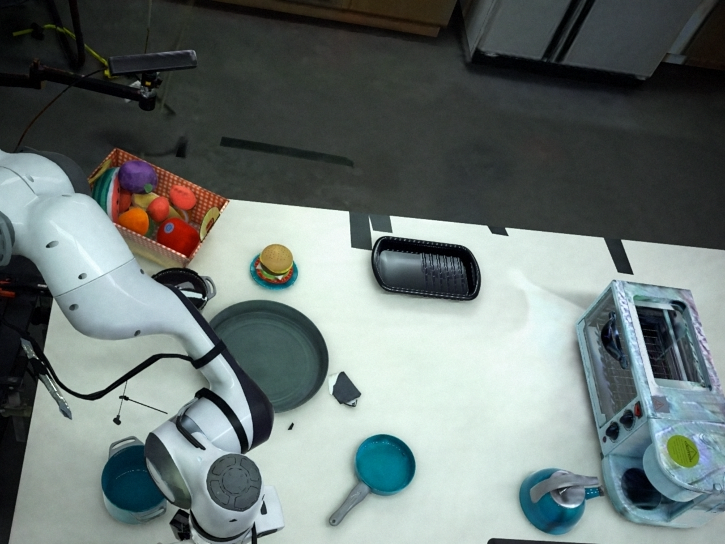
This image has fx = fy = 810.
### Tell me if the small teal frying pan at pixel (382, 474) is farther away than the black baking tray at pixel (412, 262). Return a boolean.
False

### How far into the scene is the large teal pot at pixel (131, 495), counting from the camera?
From where the picture was taken, the large teal pot at pixel (131, 495) is about 1.37 m away.

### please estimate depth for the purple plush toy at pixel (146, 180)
The purple plush toy at pixel (146, 180) appears at a camera distance of 1.62 m.

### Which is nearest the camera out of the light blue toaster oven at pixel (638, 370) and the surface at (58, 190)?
Between the light blue toaster oven at pixel (638, 370) and the surface at (58, 190), the one that comes first in depth is the surface at (58, 190).

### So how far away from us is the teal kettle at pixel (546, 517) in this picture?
Along the camera's viewing axis, the teal kettle at pixel (546, 517) is 1.49 m out.

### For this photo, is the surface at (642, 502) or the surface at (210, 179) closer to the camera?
Depth-wise, of the surface at (642, 502) and the surface at (210, 179), the nearer is the surface at (642, 502).

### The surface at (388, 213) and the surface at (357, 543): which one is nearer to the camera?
Comparing the surface at (388, 213) and the surface at (357, 543), the smaller distance from the camera belongs to the surface at (357, 543).

